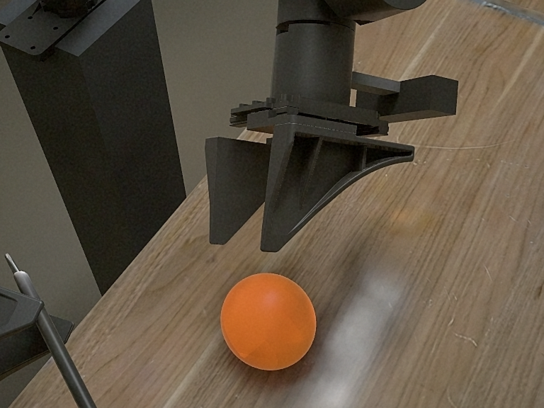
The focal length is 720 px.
1. Estimate the camera's range to the orange at (275, 314). (Unit: m) Return JSON.
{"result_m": 0.550}
2. what is distance of pixel (350, 394) to the camera
(Unit: m) Return JSON.
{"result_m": 0.586}
3. Tell me by how much pixel (265, 47) is farther from the camera than pixel (381, 129). (Unit: m) Return JSON.
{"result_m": 1.648}
4. Between pixel (308, 233) and pixel (165, 48), which is at greater depth? Return JSON.
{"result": "pixel (165, 48)"}
5. Compute the depth of pixel (445, 196) in camera coordinates. (Unit: m) Return JSON.
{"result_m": 0.706}
6. How far back from the lens is pixel (432, 316) in m? Return JSON.
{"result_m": 0.628}
